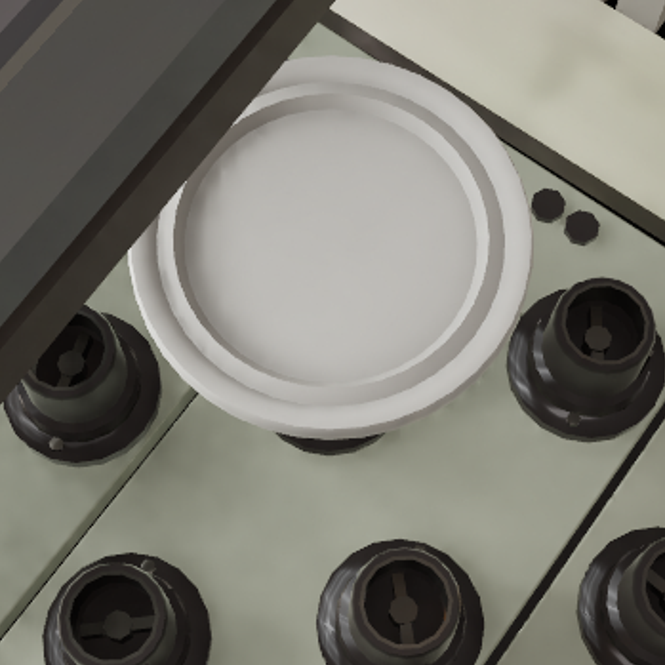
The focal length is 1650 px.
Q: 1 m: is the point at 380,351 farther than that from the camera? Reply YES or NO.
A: NO
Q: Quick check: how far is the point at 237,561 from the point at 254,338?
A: 0.15 m
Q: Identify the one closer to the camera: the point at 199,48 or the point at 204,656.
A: The point at 199,48
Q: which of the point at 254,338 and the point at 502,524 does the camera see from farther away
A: The point at 502,524
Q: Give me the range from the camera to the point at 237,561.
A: 0.61 m
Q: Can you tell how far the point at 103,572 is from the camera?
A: 0.56 m
